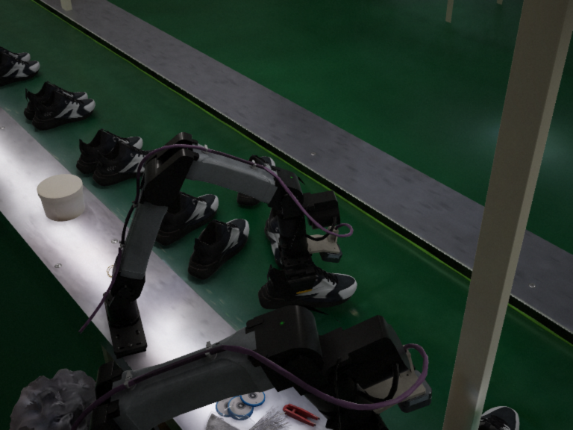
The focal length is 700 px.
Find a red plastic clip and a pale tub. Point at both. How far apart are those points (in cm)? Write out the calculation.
Red plastic clip: pixel (299, 414), depth ≈ 135.5 cm
Pale tub: pixel (59, 191), depth ≈ 184.9 cm
Difference in the image plane ≈ 76.8 cm
Depth difference = 184.9 - 135.5 = 49.4 cm
Straight-line distance = √(difference in the image plane² + depth difference²) = √(76.8² + 49.4²) = 91.3 cm
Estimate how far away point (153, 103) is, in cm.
250.3
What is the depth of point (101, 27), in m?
3.037
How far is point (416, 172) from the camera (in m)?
2.065
